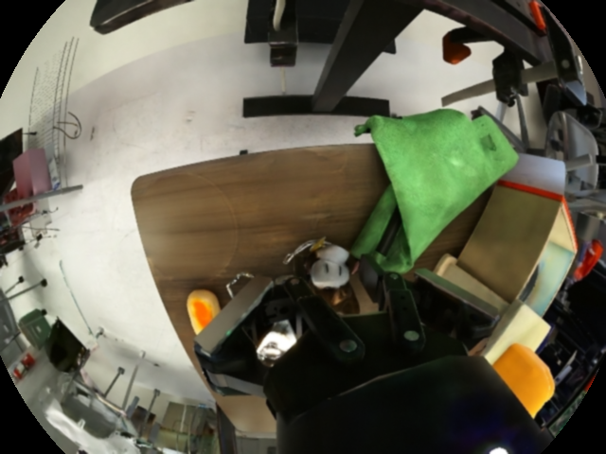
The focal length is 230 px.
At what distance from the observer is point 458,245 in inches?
8.13

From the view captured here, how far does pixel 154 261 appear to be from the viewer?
190 millimetres

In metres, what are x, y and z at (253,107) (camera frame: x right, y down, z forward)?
(-0.189, -0.455, 0.765)

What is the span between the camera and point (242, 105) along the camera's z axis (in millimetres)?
782

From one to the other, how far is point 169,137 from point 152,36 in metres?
0.58

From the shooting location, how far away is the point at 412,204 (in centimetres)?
15.5

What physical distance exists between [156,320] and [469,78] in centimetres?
213.9

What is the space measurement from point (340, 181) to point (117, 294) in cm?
143.7

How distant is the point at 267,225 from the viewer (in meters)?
0.19

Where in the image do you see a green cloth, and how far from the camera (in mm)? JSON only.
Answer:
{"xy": [417, 199], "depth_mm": 156}

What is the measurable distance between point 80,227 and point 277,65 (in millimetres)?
1438

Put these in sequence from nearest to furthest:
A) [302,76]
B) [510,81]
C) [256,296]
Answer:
[256,296]
[510,81]
[302,76]

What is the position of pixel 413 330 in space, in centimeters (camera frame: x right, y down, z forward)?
(4.3, 4.0, 7.4)

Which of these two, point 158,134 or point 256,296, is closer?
point 256,296

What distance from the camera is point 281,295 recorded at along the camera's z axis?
0.12 meters

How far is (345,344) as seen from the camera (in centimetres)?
7.0

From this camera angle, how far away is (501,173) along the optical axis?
169 millimetres

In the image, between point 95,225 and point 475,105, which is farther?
point 95,225
